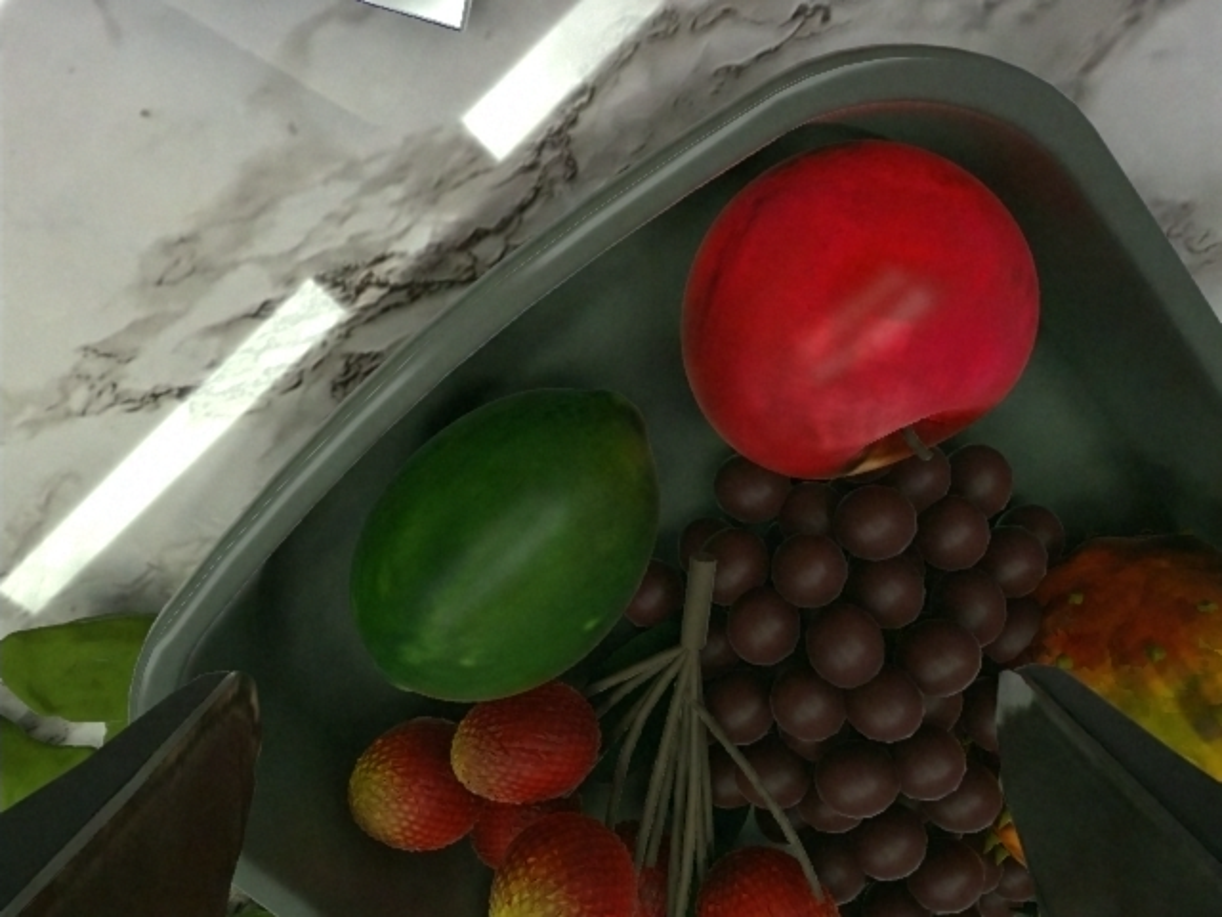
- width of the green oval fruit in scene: 0.069 m.
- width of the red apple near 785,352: 0.072 m.
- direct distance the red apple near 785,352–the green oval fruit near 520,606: 0.078 m.
